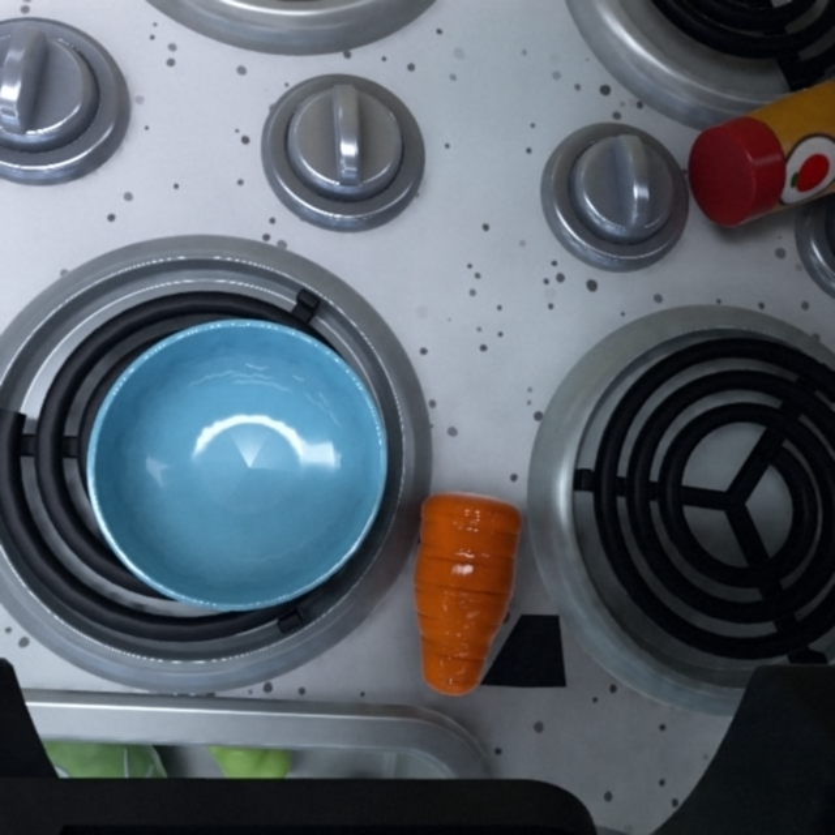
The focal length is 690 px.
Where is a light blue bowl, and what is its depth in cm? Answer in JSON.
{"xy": [238, 461], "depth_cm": 19.5}
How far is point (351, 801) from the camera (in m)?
0.038
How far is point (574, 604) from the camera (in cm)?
21.7
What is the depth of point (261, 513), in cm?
19.4
